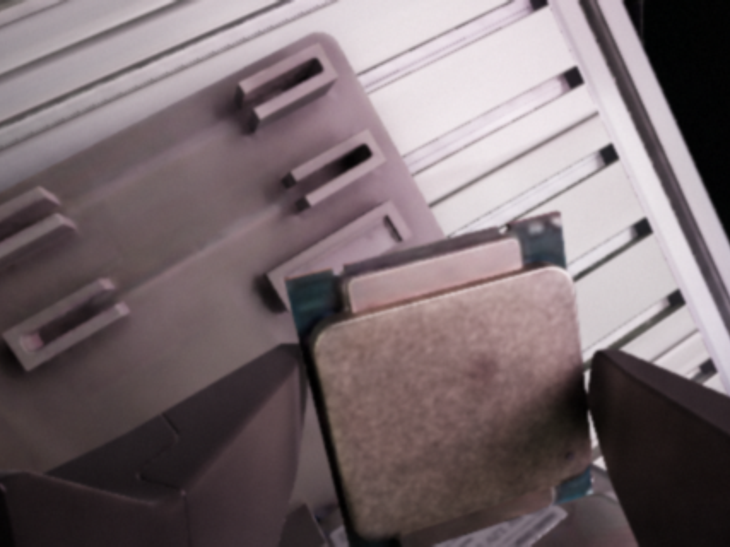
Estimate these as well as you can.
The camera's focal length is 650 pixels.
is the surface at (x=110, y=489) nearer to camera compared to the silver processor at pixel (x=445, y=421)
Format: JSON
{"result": true}
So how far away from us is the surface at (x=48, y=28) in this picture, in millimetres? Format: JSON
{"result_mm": 245}
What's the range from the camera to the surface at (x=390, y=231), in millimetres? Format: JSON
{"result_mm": 263}
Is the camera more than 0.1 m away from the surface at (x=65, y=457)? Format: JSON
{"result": true}
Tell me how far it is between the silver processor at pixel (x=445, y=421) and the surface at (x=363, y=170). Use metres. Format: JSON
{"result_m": 0.156}
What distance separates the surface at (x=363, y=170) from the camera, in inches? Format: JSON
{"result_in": 9.6}
